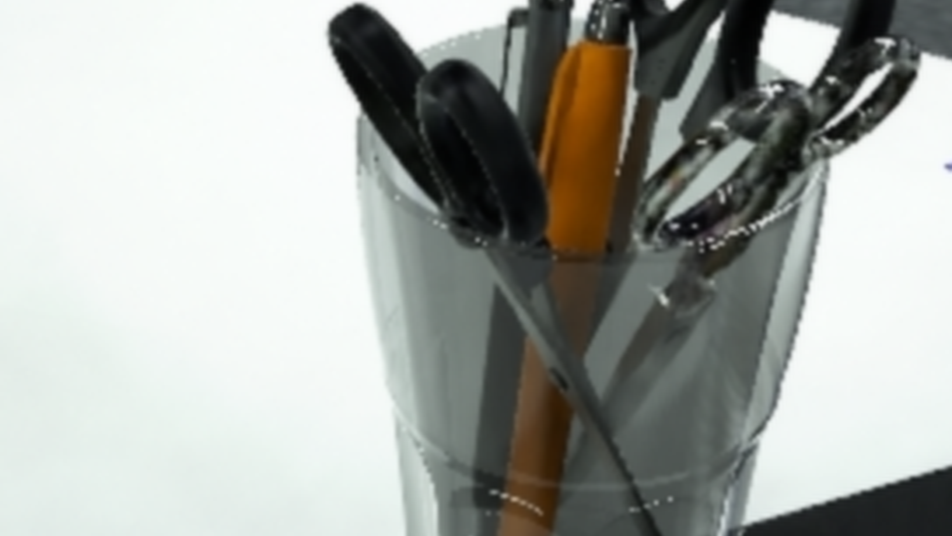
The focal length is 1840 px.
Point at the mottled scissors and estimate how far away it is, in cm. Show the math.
Pixel: (796, 155)
Edges: (638, 245), (902, 35)
Size in the image = sqrt((902 - 638)**2 + (245 - 35)**2) = 337 px
True size ~ 5.0 cm
Distance = focal length * true size / size in the image = 1840 * 5.0 / 337 = 27.3 cm
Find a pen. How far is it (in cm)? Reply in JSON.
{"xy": [544, 64], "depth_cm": 33.1}
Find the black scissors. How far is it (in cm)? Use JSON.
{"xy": [663, 40], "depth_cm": 32.2}
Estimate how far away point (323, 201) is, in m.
0.51
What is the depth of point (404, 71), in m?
0.29
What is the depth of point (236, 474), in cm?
41.5
